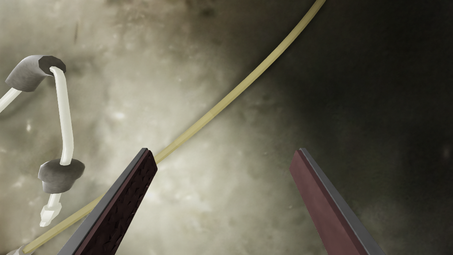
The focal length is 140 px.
**Question:** Tell me how far the end effector's fingertips are from the white tube at (64, 173). Answer in centimetres.
**Answer:** 18.6 cm

**Question:** The yellow air hose at (244, 86): still ahead of the fingertips after they advance 20 cm in the direction they face? Write 1 for yes and 0 for no.
**Answer:** 0

**Question:** Am I to the right of the yellow air hose at (244, 86), meaning I should slide left? Write 1 for yes and 0 for no.
**Answer:** 0

**Question:** Sideways, where's the point at (15, 83) compared to the fingertips in centimetres?
**Answer:** 25.1 cm to the left

